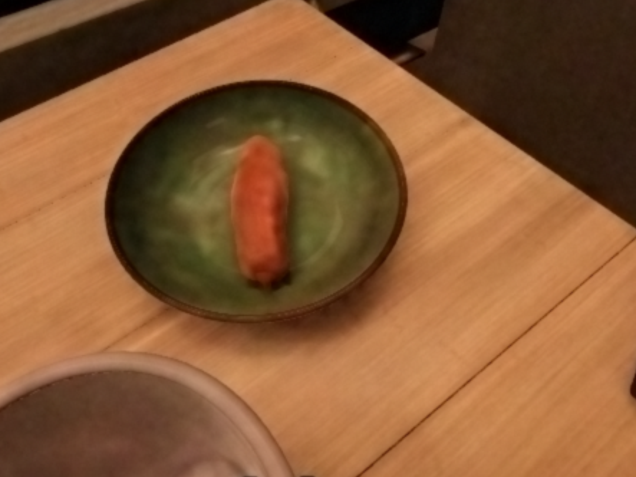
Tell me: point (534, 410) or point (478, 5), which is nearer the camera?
point (534, 410)

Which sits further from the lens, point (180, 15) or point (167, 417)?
point (180, 15)

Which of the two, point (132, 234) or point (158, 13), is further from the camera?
point (158, 13)

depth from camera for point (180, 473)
6.4 inches

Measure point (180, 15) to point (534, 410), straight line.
26.6 inches

